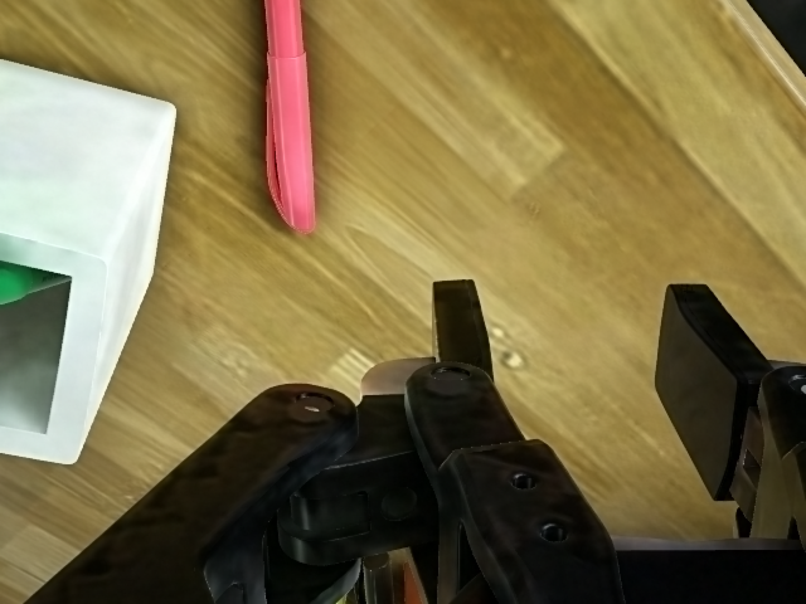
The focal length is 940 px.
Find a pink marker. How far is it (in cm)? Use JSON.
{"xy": [280, 38], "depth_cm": 27.6}
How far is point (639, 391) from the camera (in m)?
0.37
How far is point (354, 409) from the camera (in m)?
0.12
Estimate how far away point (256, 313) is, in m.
0.34
